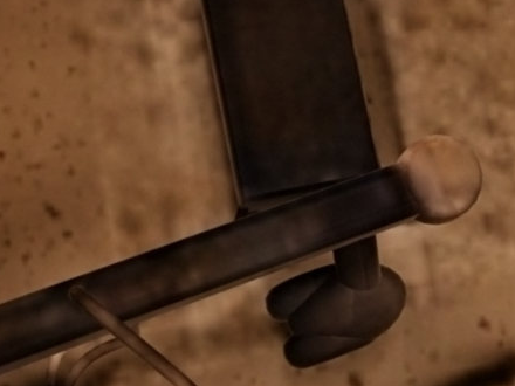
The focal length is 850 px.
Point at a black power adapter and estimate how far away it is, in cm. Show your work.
Pixel: (299, 143)
Endpoints: (217, 96), (360, 67)
Apparent span = sqrt((360 - 217)^2 + (96 - 67)^2) = 146 px
Physical span ≈ 7.2 cm
Distance = focal length * physical span / apparent span = 850 * 7.2 / 146 = 41.9 cm
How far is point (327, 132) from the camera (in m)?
0.414
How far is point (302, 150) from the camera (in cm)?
41.2
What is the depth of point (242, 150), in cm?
40.9
